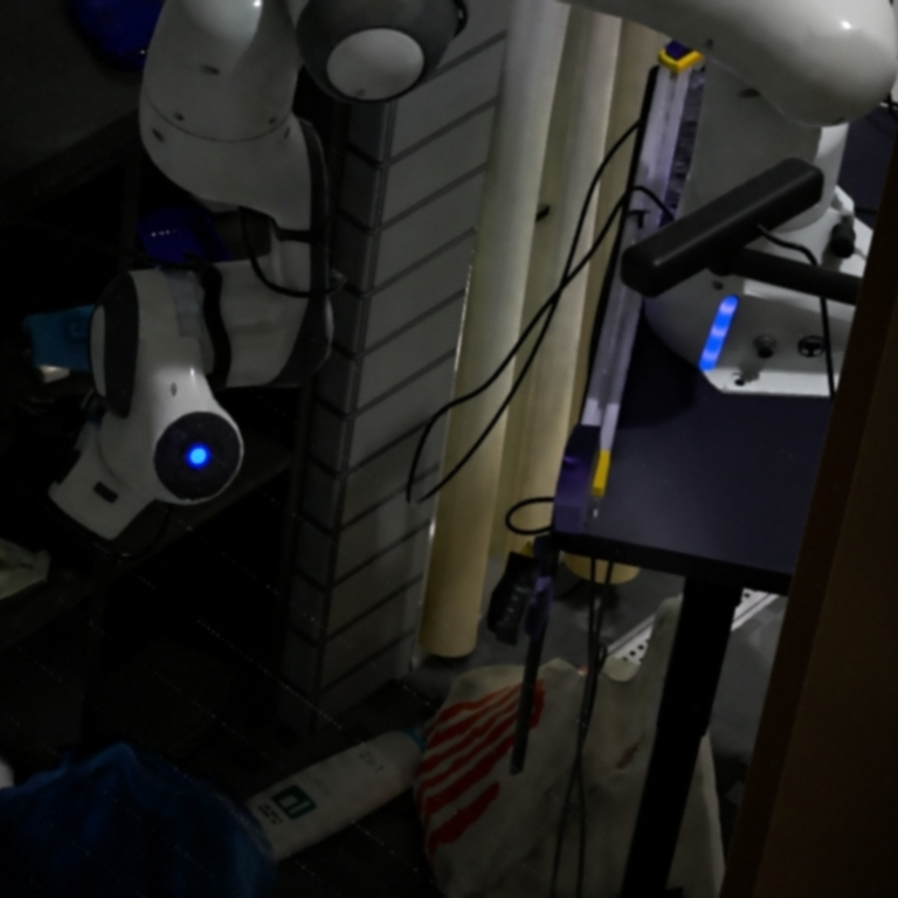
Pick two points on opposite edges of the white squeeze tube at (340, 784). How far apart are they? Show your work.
Physical size ≈ 6.9 cm
Edge pixels: (327, 758), (357, 819)
Size in pixels = sqrt((357 - 327)^2 + (819 - 758)^2) = 68 px
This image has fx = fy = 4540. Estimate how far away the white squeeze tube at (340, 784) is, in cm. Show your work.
Depth = focal length * physical size / size in pixels = 4540 * 6.9 / 68 = 460.7 cm
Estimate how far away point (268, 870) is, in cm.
407.6
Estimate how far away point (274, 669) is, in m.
4.384
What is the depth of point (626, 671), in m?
4.315
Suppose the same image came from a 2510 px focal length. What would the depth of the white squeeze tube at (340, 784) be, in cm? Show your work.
Depth = focal length * physical size / size in pixels = 2510 * 6.9 / 68 = 254.7 cm
